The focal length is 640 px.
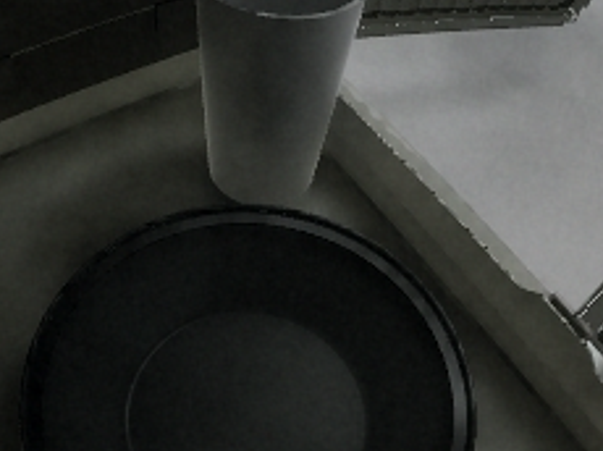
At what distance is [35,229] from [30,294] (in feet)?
0.115

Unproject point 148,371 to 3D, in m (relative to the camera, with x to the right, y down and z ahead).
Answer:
(-0.060, 0.057, 0.243)

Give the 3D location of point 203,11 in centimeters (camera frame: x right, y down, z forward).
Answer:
(-3.5, -7.8, 22.3)

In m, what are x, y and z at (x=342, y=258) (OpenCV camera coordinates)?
(0.017, 0.013, 0.261)

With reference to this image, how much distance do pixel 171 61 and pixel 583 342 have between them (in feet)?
0.792

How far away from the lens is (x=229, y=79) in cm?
23.7

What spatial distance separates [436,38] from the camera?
1.352ft

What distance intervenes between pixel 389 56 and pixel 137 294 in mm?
232

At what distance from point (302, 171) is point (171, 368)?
10.5 cm

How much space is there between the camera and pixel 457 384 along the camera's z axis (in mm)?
228

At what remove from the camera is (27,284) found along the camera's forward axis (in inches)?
10.32

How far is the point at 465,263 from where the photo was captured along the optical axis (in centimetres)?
26.4

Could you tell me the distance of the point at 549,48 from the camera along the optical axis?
42.6cm

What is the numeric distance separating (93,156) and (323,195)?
4.60 inches

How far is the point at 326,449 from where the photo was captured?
0.233 metres

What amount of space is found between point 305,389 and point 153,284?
73 mm

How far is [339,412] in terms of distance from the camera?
24.3 cm

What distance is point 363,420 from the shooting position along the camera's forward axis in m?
0.242
